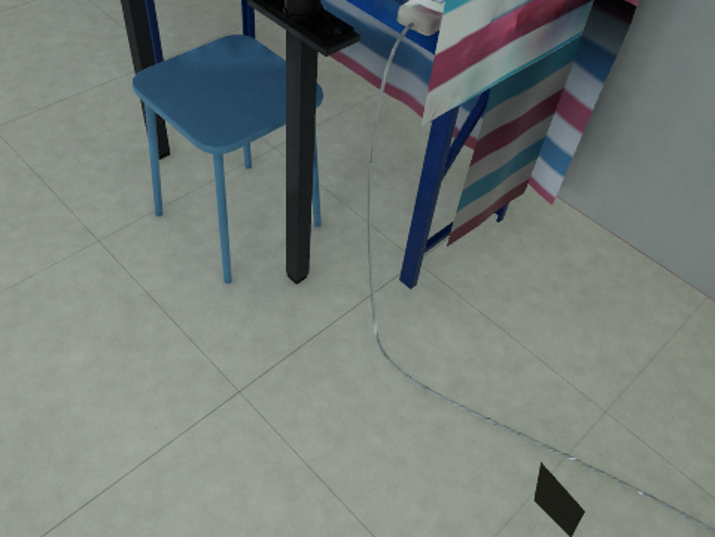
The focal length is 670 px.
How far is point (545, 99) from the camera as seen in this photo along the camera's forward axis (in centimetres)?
154.5

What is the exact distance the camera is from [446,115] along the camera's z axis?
1326mm

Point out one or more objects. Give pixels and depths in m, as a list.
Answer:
- stool (228, 94): 1.493 m

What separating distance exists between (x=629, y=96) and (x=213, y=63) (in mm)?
1030

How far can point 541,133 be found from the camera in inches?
65.41

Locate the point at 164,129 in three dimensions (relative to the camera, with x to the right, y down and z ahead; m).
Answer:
(-0.556, -0.402, 1.918)

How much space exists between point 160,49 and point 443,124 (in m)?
1.20

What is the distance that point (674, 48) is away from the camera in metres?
1.54

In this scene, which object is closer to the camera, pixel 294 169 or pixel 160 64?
pixel 294 169

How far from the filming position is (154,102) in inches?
57.26

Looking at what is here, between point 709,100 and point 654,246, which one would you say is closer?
point 709,100

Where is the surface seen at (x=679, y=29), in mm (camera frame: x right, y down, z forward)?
(728, -540, 1510)

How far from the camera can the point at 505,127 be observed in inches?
58.30

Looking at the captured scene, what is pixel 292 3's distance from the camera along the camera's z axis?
1.13 meters

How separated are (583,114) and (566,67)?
0.446 ft

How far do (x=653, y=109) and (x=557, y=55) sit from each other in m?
0.36

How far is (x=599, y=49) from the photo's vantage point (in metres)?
1.50

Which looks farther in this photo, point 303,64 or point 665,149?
point 665,149
